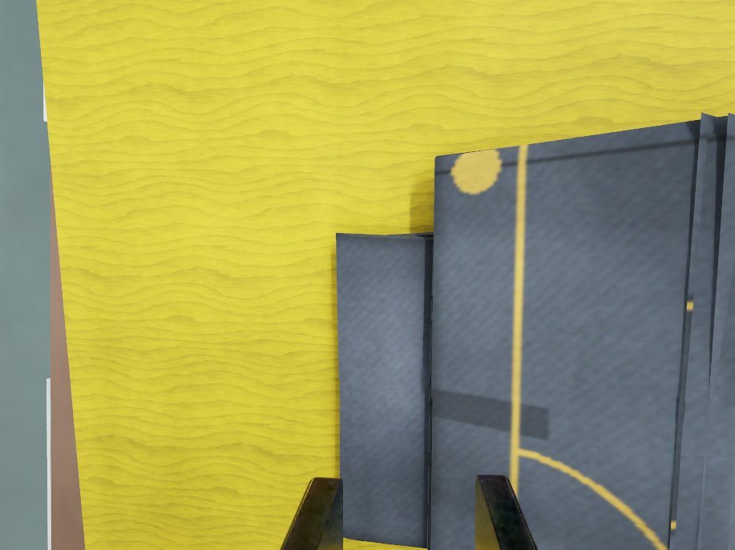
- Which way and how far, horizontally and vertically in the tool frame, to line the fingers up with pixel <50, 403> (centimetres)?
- 28.2 cm to the left / 5.0 cm down
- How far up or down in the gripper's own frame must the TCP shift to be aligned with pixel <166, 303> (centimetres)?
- 4.3 cm up
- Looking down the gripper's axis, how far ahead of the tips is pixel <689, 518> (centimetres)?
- About 0.9 cm
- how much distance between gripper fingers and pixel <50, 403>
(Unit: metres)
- About 0.354 m
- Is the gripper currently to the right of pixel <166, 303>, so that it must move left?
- Yes
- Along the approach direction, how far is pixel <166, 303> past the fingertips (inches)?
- About 3.5 in
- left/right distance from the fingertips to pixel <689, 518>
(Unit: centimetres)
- 7.3 cm to the right
